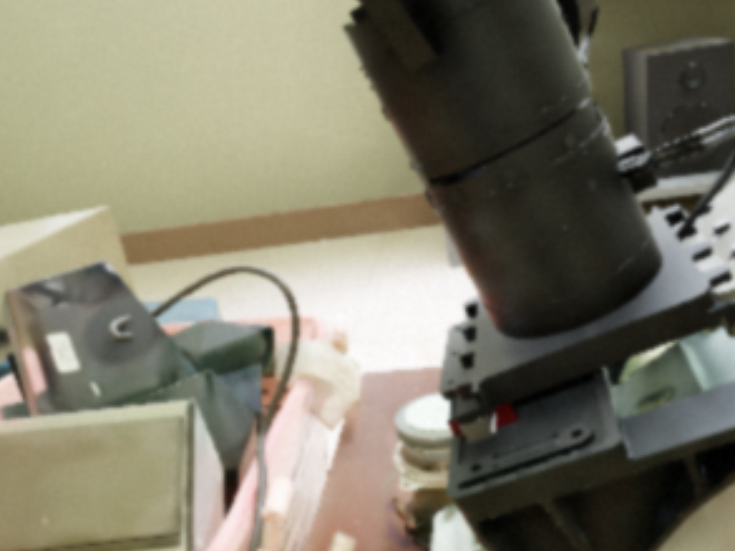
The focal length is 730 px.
**Depth-wise, which is further back, point (323, 154) or point (368, 388)?**
Point (323, 154), by depth.

**Could you work out the distance between point (368, 388) and point (177, 338)?**
It's about 21.2 centimeters.

**Say the depth of point (192, 514).**
About 45.3 centimeters from the camera.

**At what distance from the camera does point (295, 152) appear?**
207.7 centimeters.

**In this photo, does point (643, 549) lie less than 30 centimeters from the point the shot was taken from? (yes/no)**
yes

**What's the distance between point (295, 152) and point (643, 549)?**
Somewhere around 193.4 centimeters.

